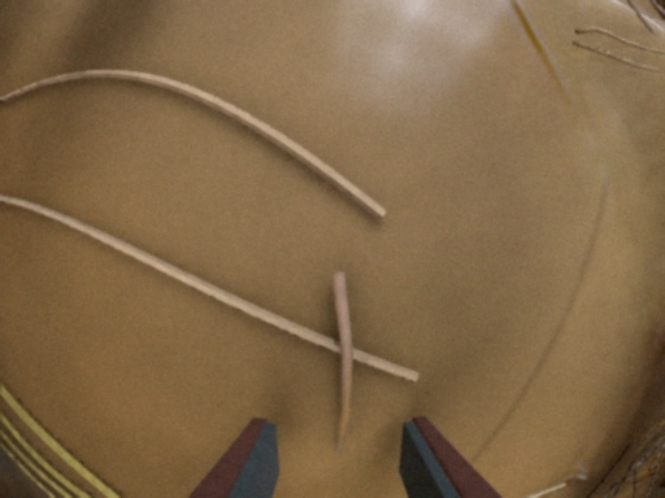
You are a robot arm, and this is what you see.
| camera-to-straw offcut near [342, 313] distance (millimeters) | 71 |
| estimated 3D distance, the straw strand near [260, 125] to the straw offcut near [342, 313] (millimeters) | 53 |
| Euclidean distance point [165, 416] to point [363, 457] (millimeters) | 77 |
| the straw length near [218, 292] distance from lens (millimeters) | 76 |
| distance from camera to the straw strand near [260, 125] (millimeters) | 70 |
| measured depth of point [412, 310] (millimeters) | 80 |
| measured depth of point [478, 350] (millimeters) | 81 |
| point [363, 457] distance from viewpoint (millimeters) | 87 |
